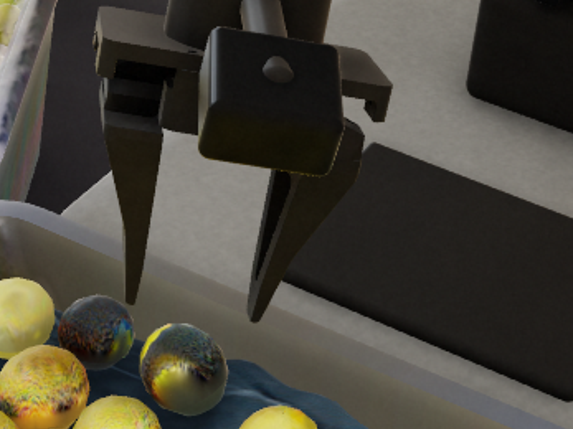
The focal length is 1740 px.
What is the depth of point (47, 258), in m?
0.96
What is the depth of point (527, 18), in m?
1.10
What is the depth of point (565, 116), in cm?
112.4
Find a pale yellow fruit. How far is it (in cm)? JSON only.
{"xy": [18, 301], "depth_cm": 66.5}
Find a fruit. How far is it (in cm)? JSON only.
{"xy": [194, 373], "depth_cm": 64.3}
